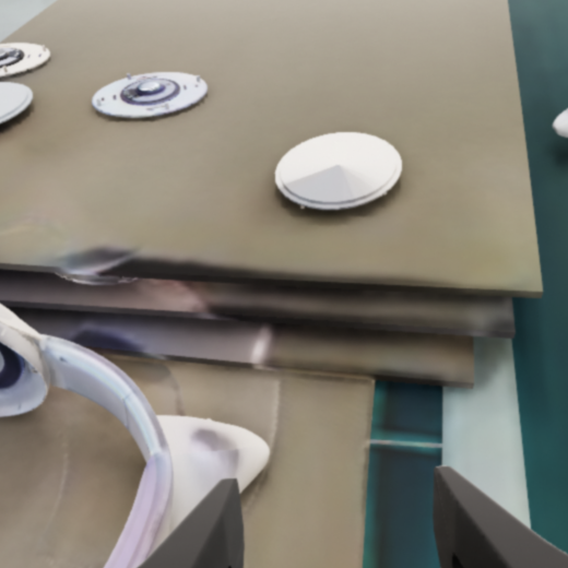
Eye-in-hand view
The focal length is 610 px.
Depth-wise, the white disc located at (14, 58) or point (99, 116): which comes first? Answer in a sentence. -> Looking at the white disc located at (14, 58) and point (99, 116), what sits nearer the lens is point (99, 116).
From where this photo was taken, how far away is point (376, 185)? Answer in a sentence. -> In this image, the depth of point (376, 185) is roughly 35.2 cm.
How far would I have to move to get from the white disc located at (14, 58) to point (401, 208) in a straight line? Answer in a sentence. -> The Euclidean distance from the white disc located at (14, 58) to point (401, 208) measures 38.8 cm.
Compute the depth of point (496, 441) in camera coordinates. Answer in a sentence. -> The z-distance from the camera to point (496, 441) is 28.1 cm.
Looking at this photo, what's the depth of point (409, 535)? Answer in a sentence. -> The z-distance from the camera to point (409, 535) is 25.5 cm.
